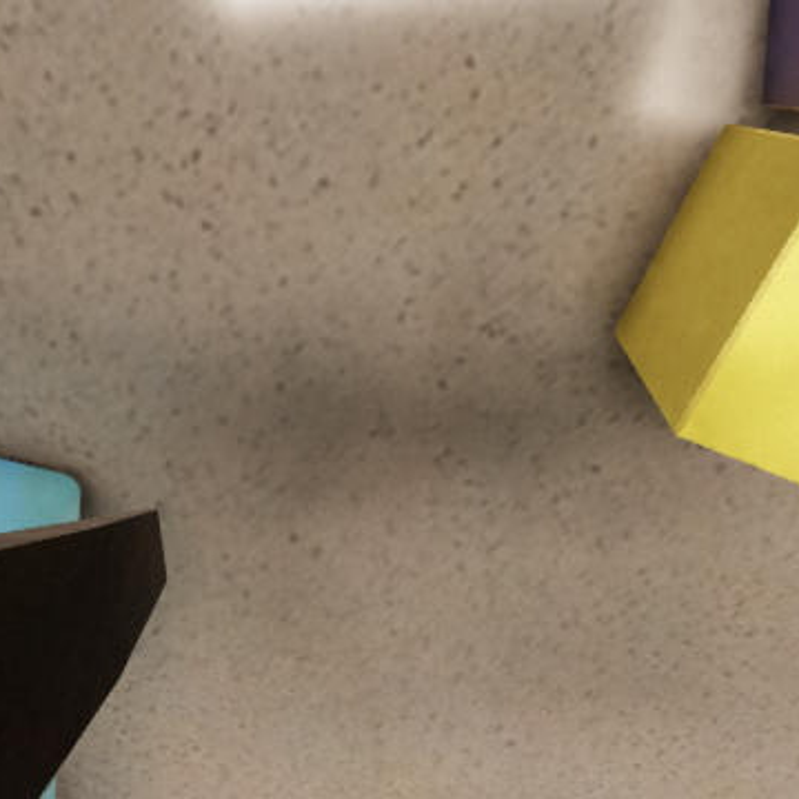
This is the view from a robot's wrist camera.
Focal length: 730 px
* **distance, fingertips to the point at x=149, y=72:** 0.141 m
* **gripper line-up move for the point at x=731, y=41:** Right: 0.058 m / up: 0.070 m
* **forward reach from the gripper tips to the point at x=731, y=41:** 0.099 m
